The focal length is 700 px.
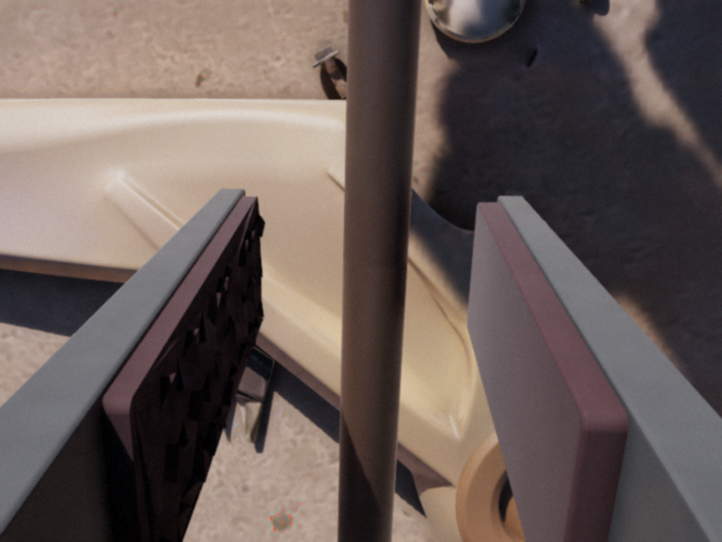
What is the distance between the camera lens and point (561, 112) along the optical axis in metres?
0.327

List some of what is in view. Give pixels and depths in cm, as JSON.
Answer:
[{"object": "bolt", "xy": [331, 66], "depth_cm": 32.7}]

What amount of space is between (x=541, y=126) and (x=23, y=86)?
0.255 meters

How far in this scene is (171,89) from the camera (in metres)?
0.344

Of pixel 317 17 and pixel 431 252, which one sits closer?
pixel 431 252

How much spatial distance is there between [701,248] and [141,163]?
0.263 m

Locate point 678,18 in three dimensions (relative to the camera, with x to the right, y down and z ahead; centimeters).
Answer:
(14.5, -11.5, 31.8)

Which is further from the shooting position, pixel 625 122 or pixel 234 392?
pixel 625 122

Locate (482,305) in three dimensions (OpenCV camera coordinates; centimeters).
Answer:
(1.6, 0.4, 8.9)

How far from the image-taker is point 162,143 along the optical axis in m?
0.312

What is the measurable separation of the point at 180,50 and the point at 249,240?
28.5 cm

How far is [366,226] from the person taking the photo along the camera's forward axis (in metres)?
0.087

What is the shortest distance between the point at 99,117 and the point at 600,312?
0.302m

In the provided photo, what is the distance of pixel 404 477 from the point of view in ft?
1.149

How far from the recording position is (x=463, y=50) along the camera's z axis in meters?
0.329

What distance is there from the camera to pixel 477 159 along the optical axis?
0.333 meters

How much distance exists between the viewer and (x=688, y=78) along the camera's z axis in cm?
32.0

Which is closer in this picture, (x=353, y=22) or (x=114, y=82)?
(x=353, y=22)
